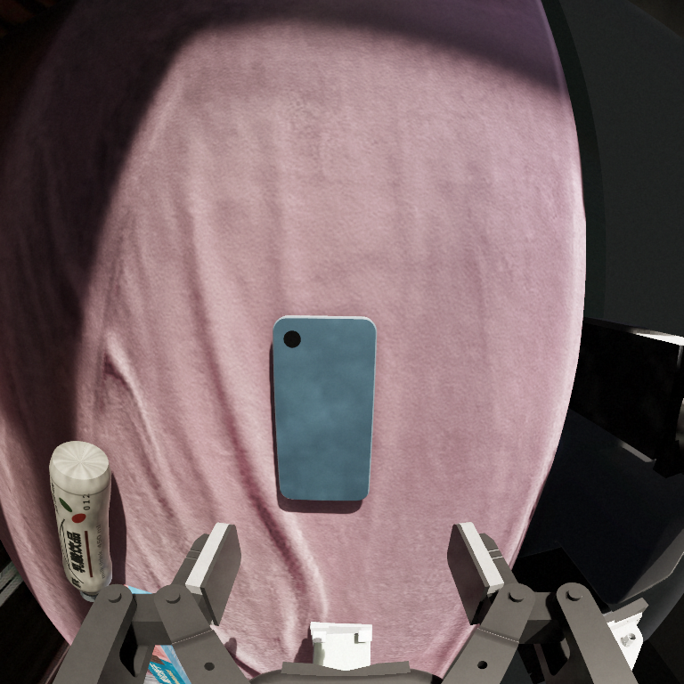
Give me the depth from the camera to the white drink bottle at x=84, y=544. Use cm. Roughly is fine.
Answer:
22
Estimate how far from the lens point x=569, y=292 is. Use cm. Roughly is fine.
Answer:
24
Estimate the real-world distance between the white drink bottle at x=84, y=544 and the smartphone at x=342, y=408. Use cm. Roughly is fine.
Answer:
28
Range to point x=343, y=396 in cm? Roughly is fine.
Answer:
24
